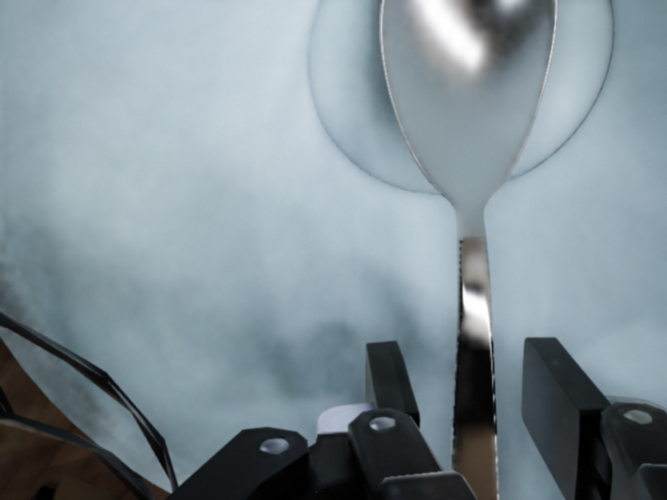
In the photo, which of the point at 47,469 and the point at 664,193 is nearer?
the point at 664,193

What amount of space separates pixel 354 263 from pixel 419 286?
0.020 m

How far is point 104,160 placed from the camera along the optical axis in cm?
13.9

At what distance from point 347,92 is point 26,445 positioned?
1623mm

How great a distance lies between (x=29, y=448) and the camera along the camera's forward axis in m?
1.576

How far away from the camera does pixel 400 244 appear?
19.5 centimetres

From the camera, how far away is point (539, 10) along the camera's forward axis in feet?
0.528

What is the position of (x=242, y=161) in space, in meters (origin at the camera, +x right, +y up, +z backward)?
(-0.022, 0.021, -0.172)

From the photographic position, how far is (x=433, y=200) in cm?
19.8

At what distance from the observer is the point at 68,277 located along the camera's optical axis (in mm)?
132

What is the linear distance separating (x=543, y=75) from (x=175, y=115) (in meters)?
0.084

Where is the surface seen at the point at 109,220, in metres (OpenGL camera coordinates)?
(-0.046, 0.006, -0.144)

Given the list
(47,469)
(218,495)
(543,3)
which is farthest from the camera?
(47,469)

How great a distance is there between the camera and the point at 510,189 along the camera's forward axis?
0.196m

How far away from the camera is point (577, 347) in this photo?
185 mm

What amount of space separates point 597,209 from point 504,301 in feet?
0.113

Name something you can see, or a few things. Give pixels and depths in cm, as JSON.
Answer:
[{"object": "spoon", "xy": [452, 69], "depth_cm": 16.8}]

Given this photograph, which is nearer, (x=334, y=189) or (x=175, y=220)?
(x=175, y=220)
